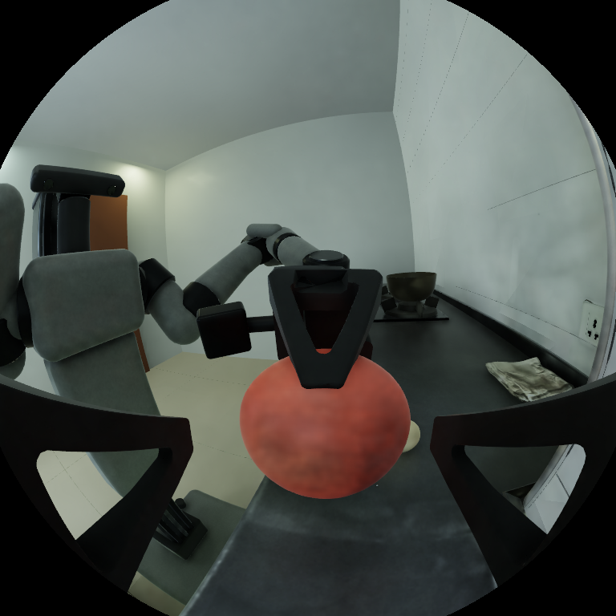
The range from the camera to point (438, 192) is 1.025m.
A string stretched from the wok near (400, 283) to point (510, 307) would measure 0.409m.
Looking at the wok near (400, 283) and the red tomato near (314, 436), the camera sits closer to the red tomato.
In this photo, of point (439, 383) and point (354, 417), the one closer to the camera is point (354, 417).
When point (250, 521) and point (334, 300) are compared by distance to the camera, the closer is point (334, 300).
